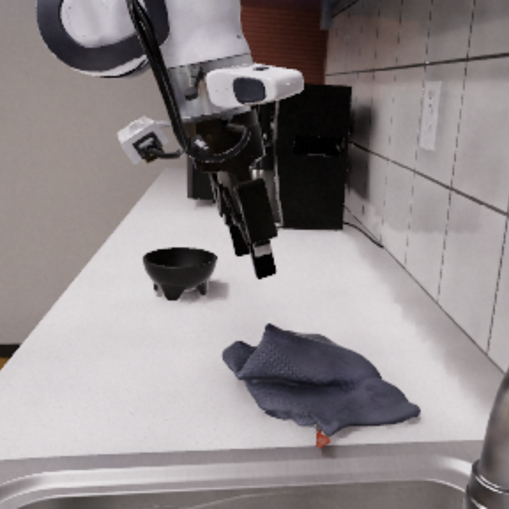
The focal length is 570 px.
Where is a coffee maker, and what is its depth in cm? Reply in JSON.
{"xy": [310, 121], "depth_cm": 138.6}
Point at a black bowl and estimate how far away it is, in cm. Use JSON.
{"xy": [168, 274], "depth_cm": 90.9}
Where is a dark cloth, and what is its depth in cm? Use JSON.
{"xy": [327, 379], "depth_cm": 64.3}
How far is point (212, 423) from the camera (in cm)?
60.5
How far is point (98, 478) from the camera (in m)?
0.51
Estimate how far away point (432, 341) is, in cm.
84.2
